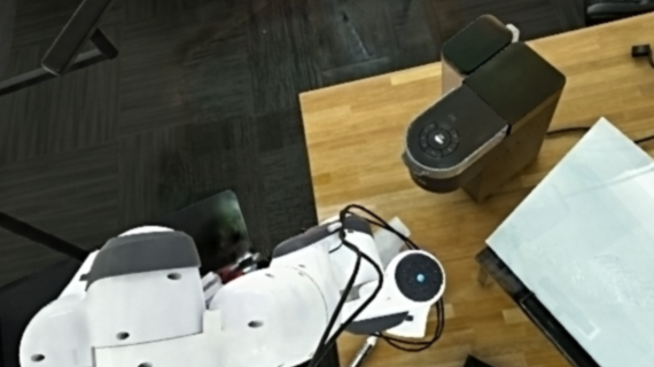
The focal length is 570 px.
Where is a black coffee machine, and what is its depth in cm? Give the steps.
Pixel: (477, 122)
Edge pixels: (416, 183), (559, 71)
Size in pixels = √((559 − 416)² + (183 − 71)²) = 182 px
True size ≈ 31.1 cm
Distance = focal length × true size ÷ size in pixels = 570 × 31.1 ÷ 182 = 97.4 cm
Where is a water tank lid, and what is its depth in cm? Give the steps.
Pixel: (490, 41)
Edge pixels: (449, 64), (503, 24)
Size in pixels = √((503 − 449)² + (64 − 24)²) = 67 px
True size ≈ 12.3 cm
Distance = focal length × true size ÷ size in pixels = 570 × 12.3 ÷ 67 = 104.6 cm
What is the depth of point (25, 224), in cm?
109.5
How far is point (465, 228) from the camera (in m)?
1.206
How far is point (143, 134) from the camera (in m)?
2.388
